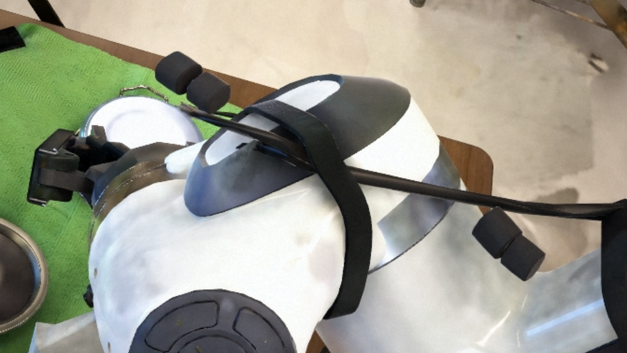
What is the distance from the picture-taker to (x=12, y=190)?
102.6 centimetres

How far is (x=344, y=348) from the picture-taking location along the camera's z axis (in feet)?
2.251

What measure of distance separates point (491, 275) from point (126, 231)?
16.6 centimetres

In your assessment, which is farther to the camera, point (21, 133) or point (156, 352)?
point (21, 133)

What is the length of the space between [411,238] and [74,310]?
0.387 metres

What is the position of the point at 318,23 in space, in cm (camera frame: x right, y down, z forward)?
(0.7, -23.2, 228.3)

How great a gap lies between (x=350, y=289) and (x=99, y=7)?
62.90 inches

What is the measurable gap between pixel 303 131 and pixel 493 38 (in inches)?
70.05

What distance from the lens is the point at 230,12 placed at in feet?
7.369

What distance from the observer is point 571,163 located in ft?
7.330

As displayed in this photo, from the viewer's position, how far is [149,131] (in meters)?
1.051

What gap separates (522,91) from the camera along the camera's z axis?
2.309m

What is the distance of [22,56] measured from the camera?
1.107 meters

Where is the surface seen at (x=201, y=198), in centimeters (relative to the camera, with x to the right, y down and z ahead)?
(-4.9, 1.0, 65.6)

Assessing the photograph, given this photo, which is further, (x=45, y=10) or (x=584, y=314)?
(x=45, y=10)

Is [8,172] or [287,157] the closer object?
[287,157]

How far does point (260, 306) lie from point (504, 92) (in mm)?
1722

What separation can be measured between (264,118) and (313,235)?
7.2 centimetres

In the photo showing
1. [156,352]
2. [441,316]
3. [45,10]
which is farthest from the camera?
[45,10]

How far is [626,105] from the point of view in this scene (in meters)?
2.354

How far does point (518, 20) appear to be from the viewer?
7.934ft

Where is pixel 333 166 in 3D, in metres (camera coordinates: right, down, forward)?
(0.008, -0.004, 0.626)

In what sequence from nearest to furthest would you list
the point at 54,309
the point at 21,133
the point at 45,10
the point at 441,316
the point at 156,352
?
the point at 156,352, the point at 441,316, the point at 54,309, the point at 21,133, the point at 45,10
